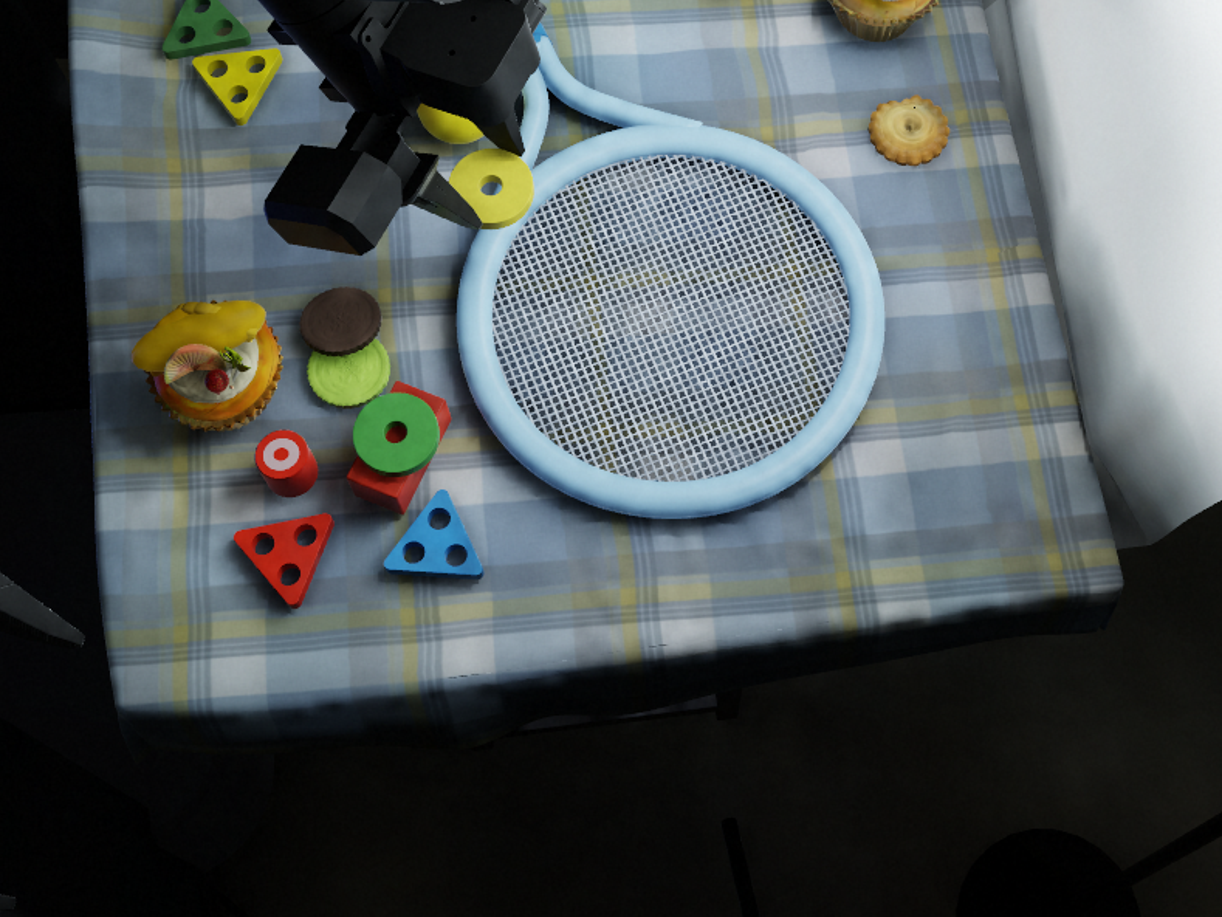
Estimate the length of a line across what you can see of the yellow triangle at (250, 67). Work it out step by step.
Real span ≈ 4.6 cm
Endpoints: (213, 96), (275, 48)
Apparent span = √((275 - 213)² + (96 - 48)²) = 78 px
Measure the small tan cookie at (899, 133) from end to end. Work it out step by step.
Real span ≈ 4.6 cm
Endpoints: (870, 141), (947, 122)
Apparent span = √((947 - 870)² + (141 - 122)²) = 79 px
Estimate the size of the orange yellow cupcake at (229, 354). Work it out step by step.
Real span ≈ 6.9 cm
Endpoints: (154, 398), (272, 330)
Apparent span = √((272 - 154)² + (398 - 330)²) = 136 px
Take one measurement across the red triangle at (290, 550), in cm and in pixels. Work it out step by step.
Real span ≈ 4.5 cm
Endpoints: (262, 574), (331, 516)
Apparent span = √((331 - 262)² + (574 - 516)²) = 90 px
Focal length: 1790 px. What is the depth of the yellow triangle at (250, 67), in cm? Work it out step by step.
Distance from the camera = focal length · real span / apparent span = 1790 · 4.6 / 78 = 105.6 cm
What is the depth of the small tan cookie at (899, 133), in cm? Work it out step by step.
Distance from the camera = focal length · real span / apparent span = 1790 · 4.6 / 79 = 104.2 cm
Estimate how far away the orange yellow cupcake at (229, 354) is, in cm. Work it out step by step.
Distance from the camera = focal length · real span / apparent span = 1790 · 6.9 / 136 = 90.8 cm
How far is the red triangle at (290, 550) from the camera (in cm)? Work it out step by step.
Distance from the camera = focal length · real span / apparent span = 1790 · 4.5 / 90 = 89.5 cm
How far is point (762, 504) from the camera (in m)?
0.939
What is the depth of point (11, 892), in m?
1.062
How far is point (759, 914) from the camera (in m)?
1.533
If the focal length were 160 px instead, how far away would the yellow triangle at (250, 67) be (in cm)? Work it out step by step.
Distance from the camera = focal length · real span / apparent span = 160 · 4.6 / 78 = 9.4 cm
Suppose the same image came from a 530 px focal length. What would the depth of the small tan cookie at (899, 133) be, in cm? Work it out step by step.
Distance from the camera = focal length · real span / apparent span = 530 · 4.6 / 79 = 30.9 cm
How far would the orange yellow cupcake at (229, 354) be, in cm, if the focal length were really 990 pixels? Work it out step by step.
Distance from the camera = focal length · real span / apparent span = 990 · 6.9 / 136 = 50.2 cm
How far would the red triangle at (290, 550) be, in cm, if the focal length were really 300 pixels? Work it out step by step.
Distance from the camera = focal length · real span / apparent span = 300 · 4.5 / 90 = 15.0 cm
